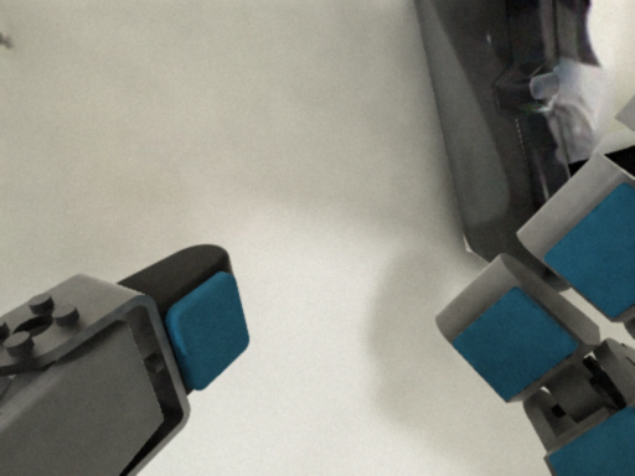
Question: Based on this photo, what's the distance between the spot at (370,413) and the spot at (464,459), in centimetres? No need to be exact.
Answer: About 5 cm.

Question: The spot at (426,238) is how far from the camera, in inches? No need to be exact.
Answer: About 8 in.

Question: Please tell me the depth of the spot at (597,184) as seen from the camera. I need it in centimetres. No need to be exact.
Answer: About 10 cm.

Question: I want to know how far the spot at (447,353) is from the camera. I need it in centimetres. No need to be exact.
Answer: About 22 cm.

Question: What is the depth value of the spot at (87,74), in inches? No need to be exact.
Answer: About 7 in.

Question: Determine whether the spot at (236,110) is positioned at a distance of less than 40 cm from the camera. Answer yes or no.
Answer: Yes.

